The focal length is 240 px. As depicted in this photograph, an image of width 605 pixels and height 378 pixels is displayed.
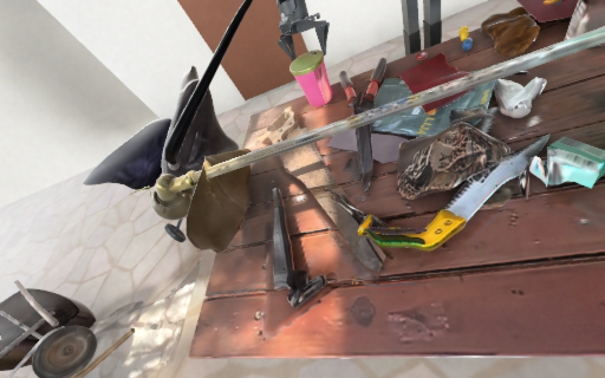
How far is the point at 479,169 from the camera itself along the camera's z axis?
41.8 cm

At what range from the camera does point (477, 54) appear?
0.631 meters

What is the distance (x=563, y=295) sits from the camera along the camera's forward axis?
31.3 centimetres

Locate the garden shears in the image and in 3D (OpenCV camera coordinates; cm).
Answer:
(349, 89), at (13.3, -28.4, 69.5)

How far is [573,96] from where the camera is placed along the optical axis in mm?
463

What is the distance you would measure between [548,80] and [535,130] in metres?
0.145

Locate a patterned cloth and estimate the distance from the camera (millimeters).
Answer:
(462,157), 432 millimeters

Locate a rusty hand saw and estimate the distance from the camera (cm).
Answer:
[312,176], 59.3 cm

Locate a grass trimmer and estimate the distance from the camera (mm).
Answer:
(219,190), 605 mm

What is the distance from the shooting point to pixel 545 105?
47.4 cm

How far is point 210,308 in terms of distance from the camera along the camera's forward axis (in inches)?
20.12

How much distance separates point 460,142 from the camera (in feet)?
1.454

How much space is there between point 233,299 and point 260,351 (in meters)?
0.119

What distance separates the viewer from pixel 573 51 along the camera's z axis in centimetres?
39.0

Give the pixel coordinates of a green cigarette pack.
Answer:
(560, 165)

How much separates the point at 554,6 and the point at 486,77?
429mm

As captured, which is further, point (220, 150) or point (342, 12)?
point (342, 12)

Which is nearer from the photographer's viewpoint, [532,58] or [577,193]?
[577,193]

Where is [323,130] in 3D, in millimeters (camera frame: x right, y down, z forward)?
(42, -119, 498)

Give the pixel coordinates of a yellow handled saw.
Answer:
(433,230)

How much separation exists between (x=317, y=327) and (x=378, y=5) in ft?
8.484

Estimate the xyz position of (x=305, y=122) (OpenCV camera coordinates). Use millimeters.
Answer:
(9, -210, 767)
